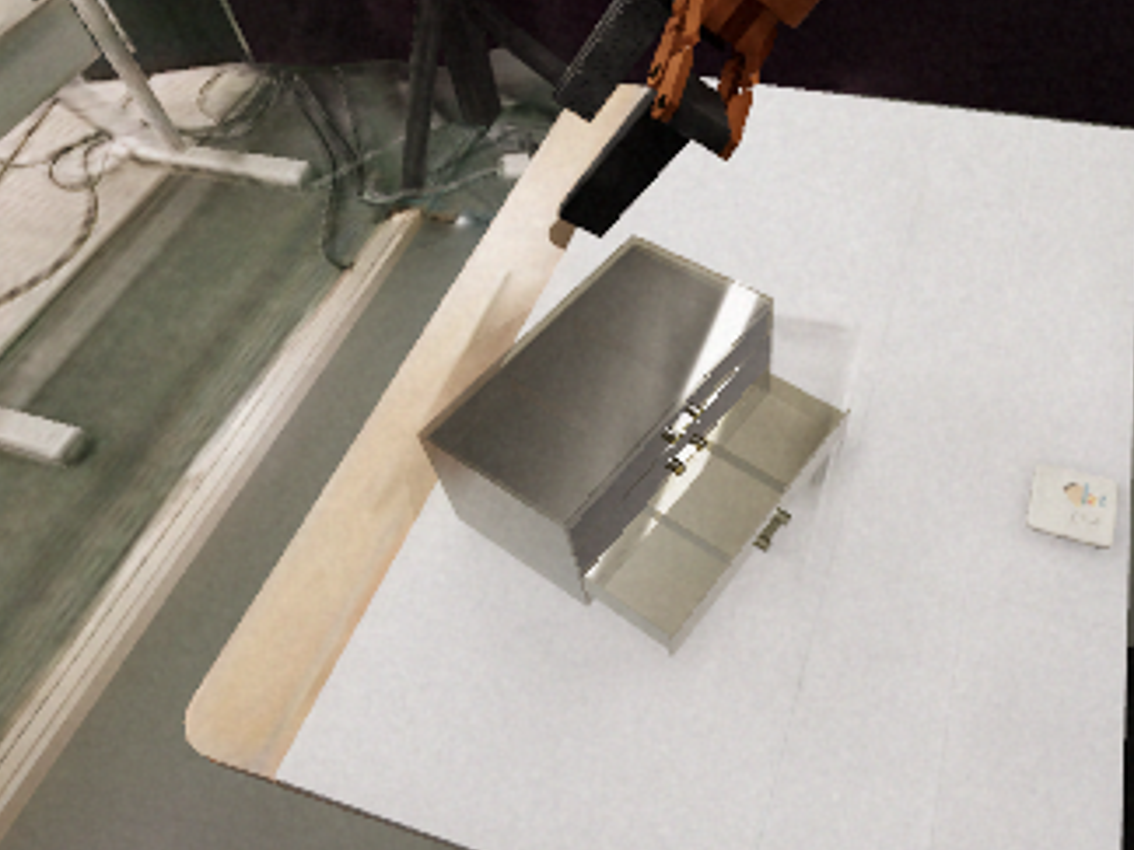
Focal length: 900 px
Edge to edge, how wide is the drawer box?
25 cm
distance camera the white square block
63 cm
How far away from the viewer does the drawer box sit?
67 cm
